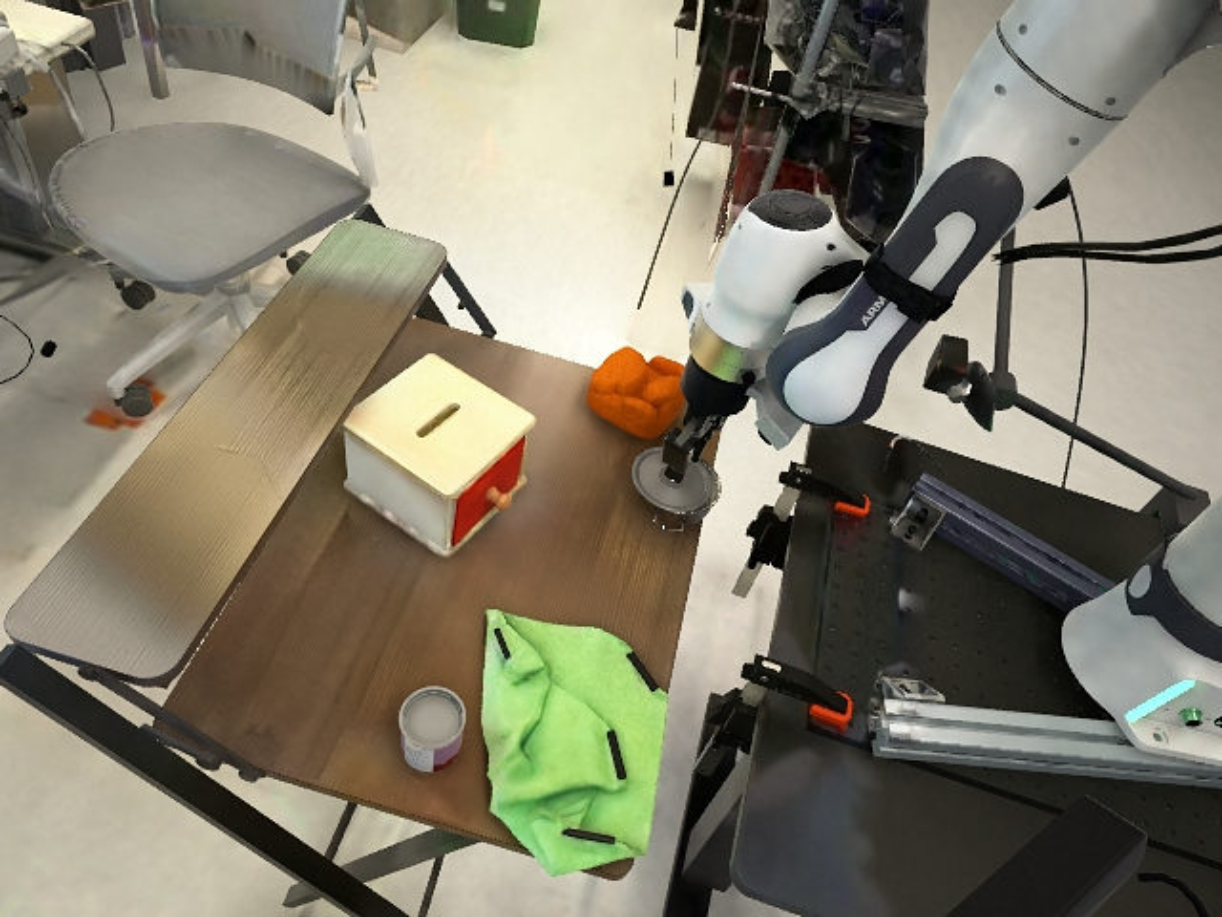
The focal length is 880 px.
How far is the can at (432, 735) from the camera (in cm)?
78.7
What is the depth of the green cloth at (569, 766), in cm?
84.8
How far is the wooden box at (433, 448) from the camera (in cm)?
93.4
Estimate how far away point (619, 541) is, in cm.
101.5
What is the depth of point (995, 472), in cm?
110.6
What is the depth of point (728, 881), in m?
1.398
